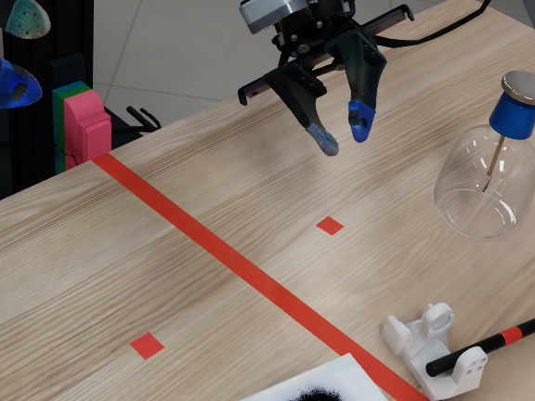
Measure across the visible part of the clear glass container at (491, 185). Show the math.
True size: about 9.2 cm
Opposite edges: (441, 166), (533, 202)
Apparent size = sqrt((533 - 441)^2 + (202 - 166)^2) = 99 px
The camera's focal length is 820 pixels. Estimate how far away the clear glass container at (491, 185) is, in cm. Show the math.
Distance = focal length * true size / apparent size = 820 * 9.2 / 99 = 76.2 cm
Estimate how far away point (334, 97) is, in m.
0.939
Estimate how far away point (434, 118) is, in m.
0.942
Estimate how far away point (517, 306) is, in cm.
73.0
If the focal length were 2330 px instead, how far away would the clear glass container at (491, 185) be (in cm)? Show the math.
Distance = focal length * true size / apparent size = 2330 * 9.2 / 99 = 216.5 cm
